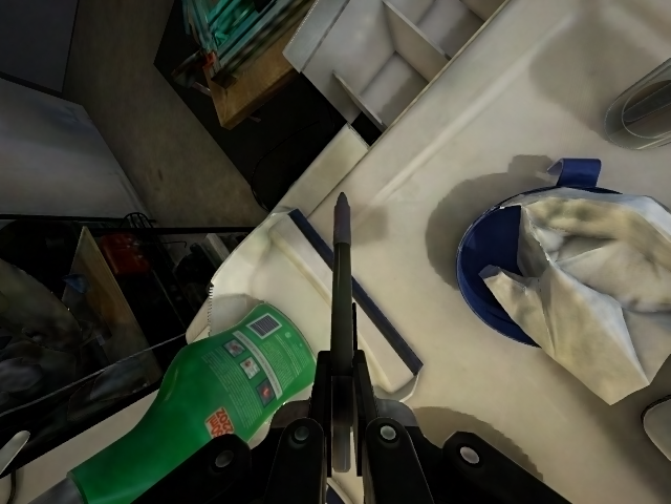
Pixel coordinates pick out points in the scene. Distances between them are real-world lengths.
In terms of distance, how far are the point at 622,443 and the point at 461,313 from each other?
0.466 feet

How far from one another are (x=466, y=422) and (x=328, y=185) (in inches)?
11.11

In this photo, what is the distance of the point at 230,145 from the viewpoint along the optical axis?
1.70 m

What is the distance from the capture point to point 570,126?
16.5 cm

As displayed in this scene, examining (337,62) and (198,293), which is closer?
(337,62)

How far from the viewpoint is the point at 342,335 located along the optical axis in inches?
3.81

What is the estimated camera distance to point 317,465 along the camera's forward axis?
5.1 centimetres

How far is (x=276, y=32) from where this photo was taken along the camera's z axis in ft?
1.45

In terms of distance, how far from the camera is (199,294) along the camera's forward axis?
3.481 ft

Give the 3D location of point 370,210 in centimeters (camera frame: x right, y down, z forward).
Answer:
(3.8, -4.4, 23.7)

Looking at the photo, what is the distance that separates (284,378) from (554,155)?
315mm

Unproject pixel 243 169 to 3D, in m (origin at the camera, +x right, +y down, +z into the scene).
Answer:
(-0.686, -0.616, 1.663)

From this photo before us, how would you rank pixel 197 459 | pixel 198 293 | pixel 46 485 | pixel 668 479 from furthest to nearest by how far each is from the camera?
pixel 198 293 → pixel 46 485 → pixel 668 479 → pixel 197 459

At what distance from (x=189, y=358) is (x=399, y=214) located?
240 millimetres

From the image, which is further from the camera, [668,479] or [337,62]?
[337,62]

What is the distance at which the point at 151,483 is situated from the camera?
14.0 centimetres

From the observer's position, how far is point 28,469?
300 millimetres
